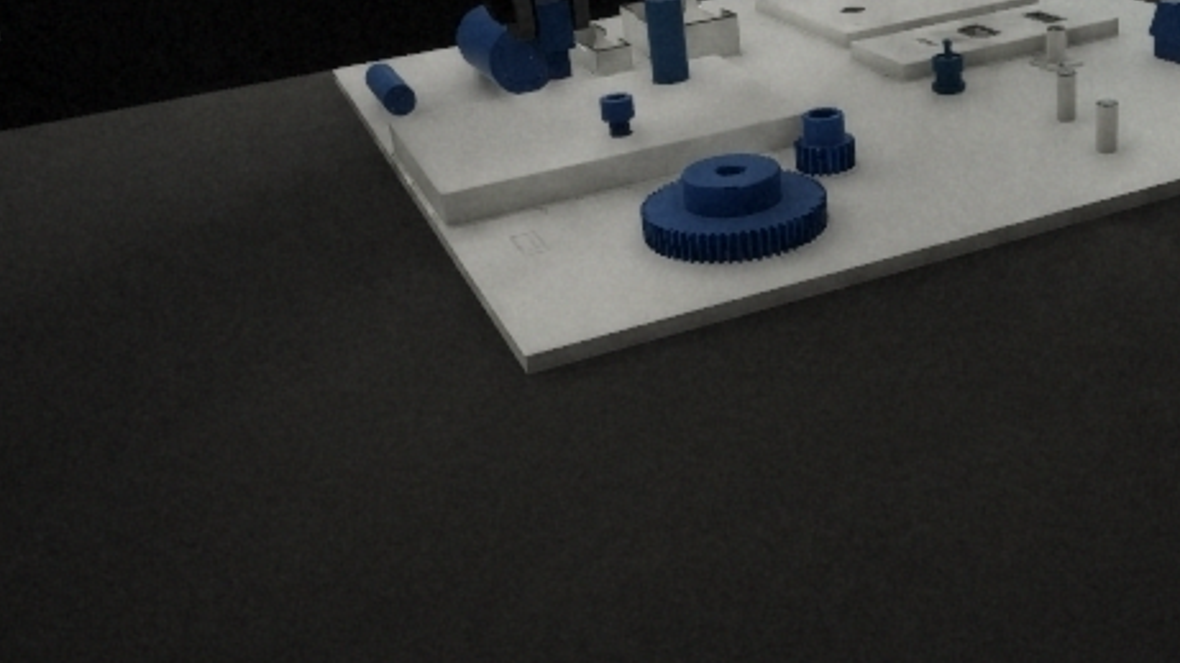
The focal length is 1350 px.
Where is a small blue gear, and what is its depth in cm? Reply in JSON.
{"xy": [830, 136], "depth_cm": 49.2}
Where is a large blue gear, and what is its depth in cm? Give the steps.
Pixel: (694, 223)
Edges: (640, 208), (826, 208)
Size in the image = 826 - 640 = 186 px
Real size ≈ 6.2 cm
Distance = focal length * real size / size in the image = 1350 * 6.2 / 186 = 45.0 cm
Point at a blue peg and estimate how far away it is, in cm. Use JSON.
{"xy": [664, 60], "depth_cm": 57.4}
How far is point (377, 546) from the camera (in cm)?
31.2
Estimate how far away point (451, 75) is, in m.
0.68
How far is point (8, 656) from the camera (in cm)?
28.6
